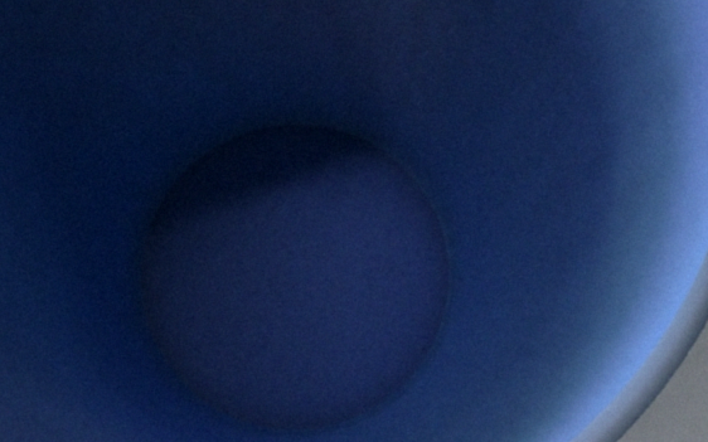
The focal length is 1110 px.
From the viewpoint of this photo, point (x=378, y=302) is 7.1 inches away.
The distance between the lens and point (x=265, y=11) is 6.0 inches.
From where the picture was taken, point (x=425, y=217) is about 7.2 inches away.
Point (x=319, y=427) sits 6.9 inches from the camera.
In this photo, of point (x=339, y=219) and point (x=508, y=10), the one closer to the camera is point (x=508, y=10).
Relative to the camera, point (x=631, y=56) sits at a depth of 4.1 inches.
